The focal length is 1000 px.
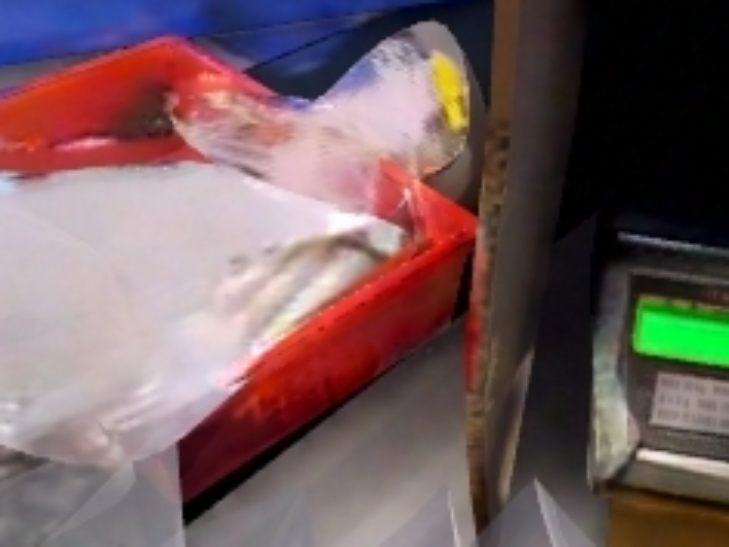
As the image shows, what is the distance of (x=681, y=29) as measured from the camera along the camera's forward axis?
735 millimetres

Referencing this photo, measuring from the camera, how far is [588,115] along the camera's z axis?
2.629 feet

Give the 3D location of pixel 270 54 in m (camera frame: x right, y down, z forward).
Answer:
(-0.073, -0.185, 0.897)

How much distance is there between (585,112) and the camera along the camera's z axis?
2.626 ft

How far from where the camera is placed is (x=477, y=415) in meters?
0.410

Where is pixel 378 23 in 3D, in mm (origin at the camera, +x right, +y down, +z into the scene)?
(18, -231, 957)

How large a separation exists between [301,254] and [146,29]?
420 millimetres

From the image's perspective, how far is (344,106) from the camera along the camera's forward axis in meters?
0.659

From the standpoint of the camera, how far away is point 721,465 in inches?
18.51

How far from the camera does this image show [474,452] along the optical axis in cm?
42.6

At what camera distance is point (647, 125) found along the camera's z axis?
594 millimetres

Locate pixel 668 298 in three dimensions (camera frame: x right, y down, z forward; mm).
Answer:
(160, 12, 505)

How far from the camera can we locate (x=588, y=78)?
78.2cm
